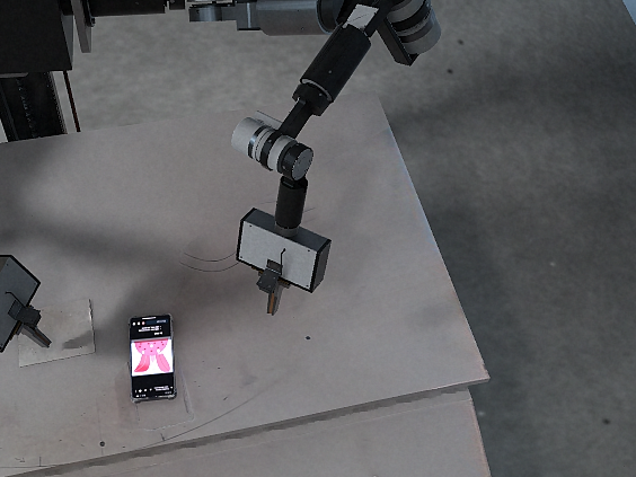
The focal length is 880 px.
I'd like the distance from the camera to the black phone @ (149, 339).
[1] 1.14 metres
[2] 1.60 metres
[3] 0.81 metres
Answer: [2] 1.60 metres
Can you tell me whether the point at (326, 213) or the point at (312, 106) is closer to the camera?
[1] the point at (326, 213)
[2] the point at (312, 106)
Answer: [2] the point at (312, 106)
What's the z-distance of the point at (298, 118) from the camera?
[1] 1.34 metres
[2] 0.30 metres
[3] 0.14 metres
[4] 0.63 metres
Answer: [1] 1.34 metres
